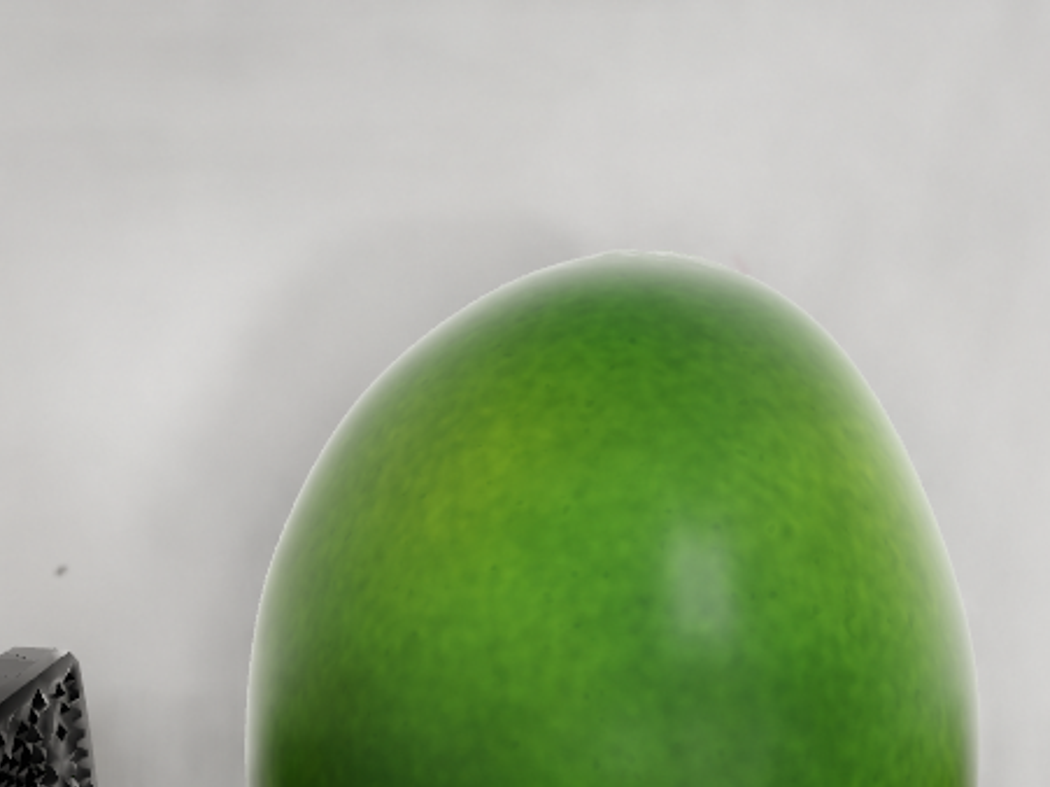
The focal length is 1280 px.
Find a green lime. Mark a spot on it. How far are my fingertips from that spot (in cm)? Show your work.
Where the fingertips would meet: at (593, 746), depth ≈ 12.2 cm
Green lime: at (690, 504), depth ≈ 9.1 cm
Ahead = object depth − fingertip depth = 9.1 − 12.2 = -3.1 cm
Right of the fingertips ≈ 0.6 cm
Down from the fingertips ≈ -2.2 cm
Total distance = √(ahead² + right² + down²) = √((-3.1)² + 0.6² + (-2.2)²) = 3.8 cm
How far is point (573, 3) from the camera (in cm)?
15.6
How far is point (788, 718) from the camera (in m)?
0.087
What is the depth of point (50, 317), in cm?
15.8
